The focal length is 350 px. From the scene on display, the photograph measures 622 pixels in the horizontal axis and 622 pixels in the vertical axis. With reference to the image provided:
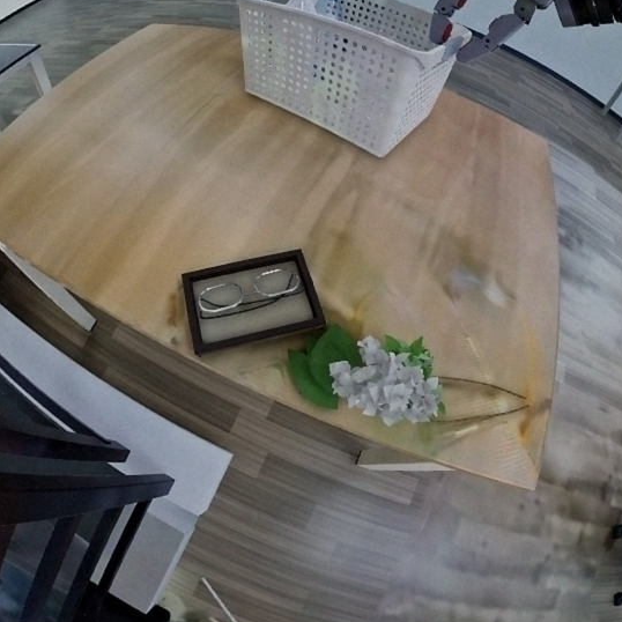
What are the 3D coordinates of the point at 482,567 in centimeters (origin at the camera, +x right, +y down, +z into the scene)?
(59.2, 89.5, 89.9)

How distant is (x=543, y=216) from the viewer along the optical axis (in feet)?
1.785

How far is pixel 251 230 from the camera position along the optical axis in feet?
1.501

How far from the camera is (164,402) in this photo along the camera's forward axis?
1.050m

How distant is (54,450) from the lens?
1.641 feet

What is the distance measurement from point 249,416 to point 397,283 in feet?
2.565

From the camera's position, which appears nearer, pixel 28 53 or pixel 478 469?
pixel 478 469

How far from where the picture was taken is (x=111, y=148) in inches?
19.94

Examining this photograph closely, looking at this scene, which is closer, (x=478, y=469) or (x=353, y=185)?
(x=478, y=469)

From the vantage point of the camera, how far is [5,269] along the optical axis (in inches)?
45.73

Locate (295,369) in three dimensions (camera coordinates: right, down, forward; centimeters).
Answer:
(-1.7, 6.4, 38.2)

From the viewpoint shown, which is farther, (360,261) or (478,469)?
(360,261)

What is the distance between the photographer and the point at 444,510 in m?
0.986

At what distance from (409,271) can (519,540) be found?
119.6 centimetres

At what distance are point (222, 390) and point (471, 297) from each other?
2.815 feet

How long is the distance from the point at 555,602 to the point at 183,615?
4.539ft

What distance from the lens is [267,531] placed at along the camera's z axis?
92.2 cm

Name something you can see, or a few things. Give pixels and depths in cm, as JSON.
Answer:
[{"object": "thin rimmed eyeglasses", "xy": [278, 284], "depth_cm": 39.8}, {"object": "white plastic basket", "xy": [402, 93], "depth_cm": 41.9}, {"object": "dark brown shallow tray", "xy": [259, 320], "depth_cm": 39.2}]
